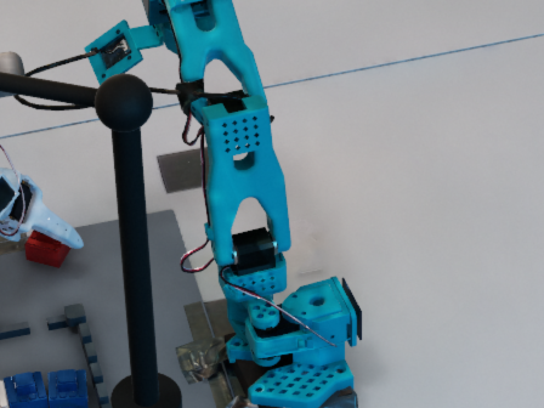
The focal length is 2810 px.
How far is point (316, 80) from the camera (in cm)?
263.8
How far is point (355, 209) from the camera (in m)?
2.510
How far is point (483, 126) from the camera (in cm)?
258.0
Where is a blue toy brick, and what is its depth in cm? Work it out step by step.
Pixel: (75, 386)
Opposite edges: (48, 393), (87, 390)
Apparent size = sqrt((87 - 48)^2 + (393 - 390)^2) = 39 px
Actual size: about 3.2 cm
Depth = focal length * actual size / apparent size = 2810 * 3.2 / 39 = 230.6 cm
